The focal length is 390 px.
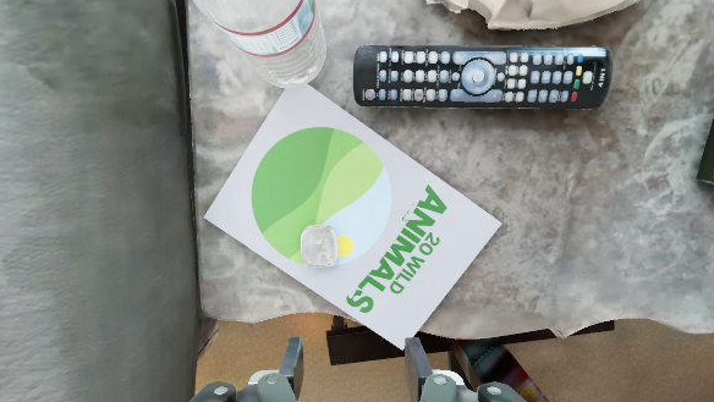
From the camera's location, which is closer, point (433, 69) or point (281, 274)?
point (433, 69)

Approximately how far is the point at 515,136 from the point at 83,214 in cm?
34.1

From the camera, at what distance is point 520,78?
1.046ft

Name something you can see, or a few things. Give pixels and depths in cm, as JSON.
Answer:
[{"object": "black remote control", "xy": [476, 71], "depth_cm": 31.7}, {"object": "magazine", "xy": [385, 265], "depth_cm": 36.6}]

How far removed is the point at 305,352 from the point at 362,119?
0.798m

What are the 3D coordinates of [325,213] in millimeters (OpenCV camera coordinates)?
(-29, 12, 358)

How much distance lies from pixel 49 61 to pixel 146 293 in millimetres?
163

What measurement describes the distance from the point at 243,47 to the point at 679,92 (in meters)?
0.366

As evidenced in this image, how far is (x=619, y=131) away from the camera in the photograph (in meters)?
0.359

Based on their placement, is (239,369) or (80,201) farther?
(239,369)

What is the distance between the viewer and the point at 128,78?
0.266 m

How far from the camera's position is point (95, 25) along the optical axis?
0.245m

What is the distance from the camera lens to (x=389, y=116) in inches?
13.92

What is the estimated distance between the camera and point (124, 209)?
26.8 centimetres

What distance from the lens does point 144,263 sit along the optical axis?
0.934 ft

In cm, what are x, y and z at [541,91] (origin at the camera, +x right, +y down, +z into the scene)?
(14.4, -8.6, 32.0)

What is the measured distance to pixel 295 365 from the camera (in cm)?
16.5

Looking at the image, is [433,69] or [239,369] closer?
[433,69]
